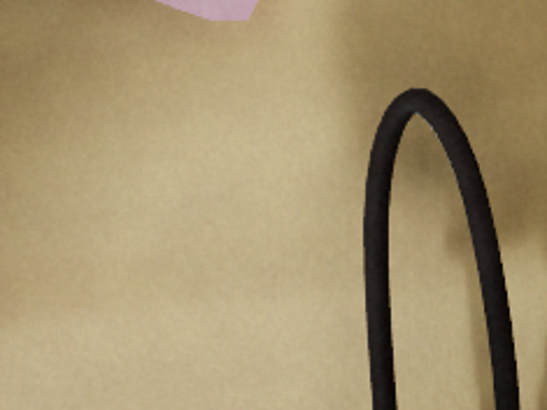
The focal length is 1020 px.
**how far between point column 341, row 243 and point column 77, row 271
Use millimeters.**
38 mm

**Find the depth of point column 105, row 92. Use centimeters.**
14.5 cm

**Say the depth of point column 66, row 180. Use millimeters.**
147 mm

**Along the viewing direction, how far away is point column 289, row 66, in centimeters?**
14.2 cm

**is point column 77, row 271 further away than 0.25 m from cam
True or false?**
false

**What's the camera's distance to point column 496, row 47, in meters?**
0.138 m

